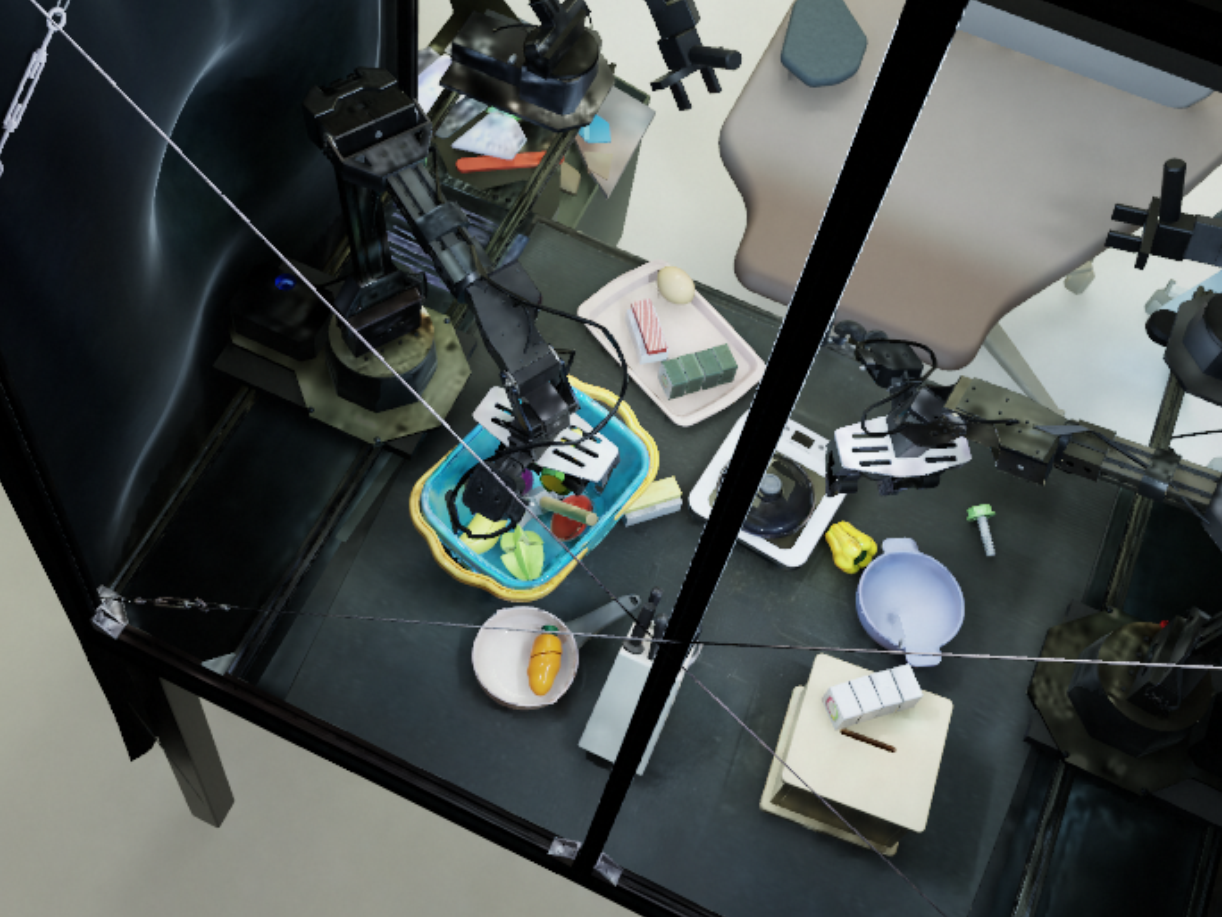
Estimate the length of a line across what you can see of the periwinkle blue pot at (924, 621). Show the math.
True span ≈ 12.0 cm
Edge pixels: (866, 568), (952, 638)
Apparent span = √((952 − 866)² + (638 − 568)²) = 111 px
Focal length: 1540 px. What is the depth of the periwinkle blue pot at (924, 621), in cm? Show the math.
Depth = focal length × true span / apparent span = 1540 × 12.0 / 111 = 166.5 cm
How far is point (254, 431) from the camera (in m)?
1.858
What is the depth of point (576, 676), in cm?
172.5
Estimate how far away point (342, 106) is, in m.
1.508
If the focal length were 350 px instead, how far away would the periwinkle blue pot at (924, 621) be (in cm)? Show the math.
Depth = focal length × true span / apparent span = 350 × 12.0 / 111 = 37.8 cm
